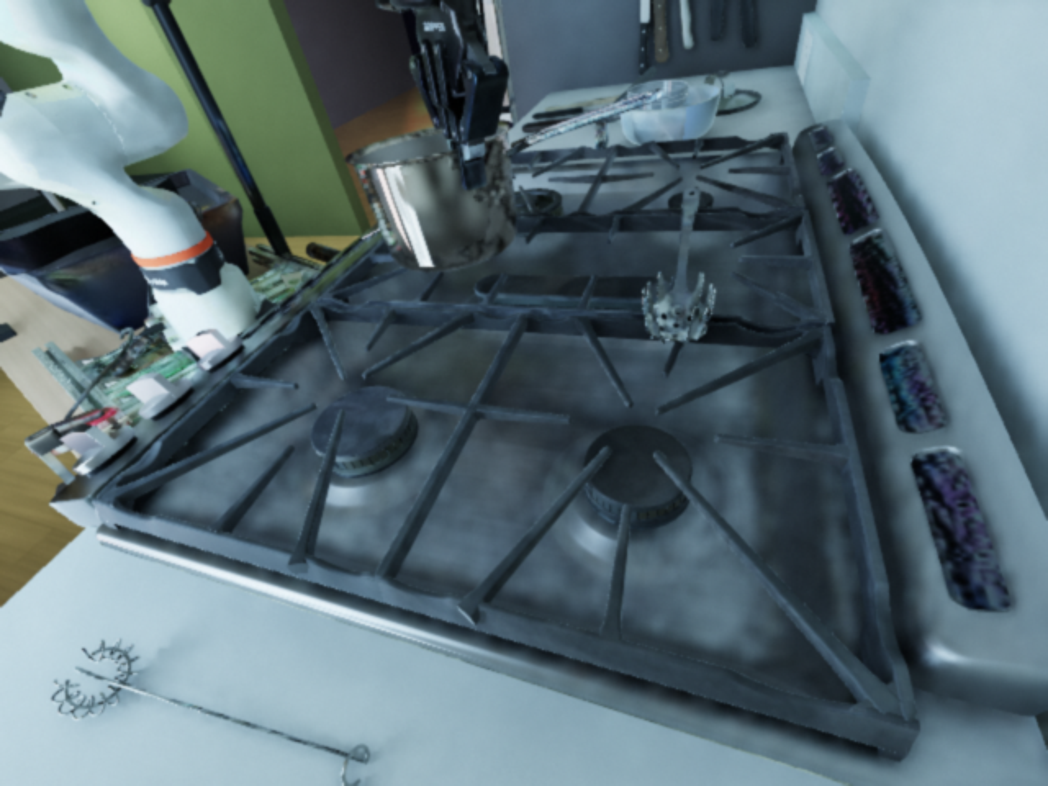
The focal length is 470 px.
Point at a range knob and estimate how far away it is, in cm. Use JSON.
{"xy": [92, 457], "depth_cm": 39.7}
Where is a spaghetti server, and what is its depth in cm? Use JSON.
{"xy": [672, 298], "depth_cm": 40.5}
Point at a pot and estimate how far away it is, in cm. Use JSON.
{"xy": [483, 216], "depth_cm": 44.0}
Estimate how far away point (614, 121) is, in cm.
102.8
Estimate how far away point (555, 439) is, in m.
0.422
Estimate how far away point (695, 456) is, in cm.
37.4
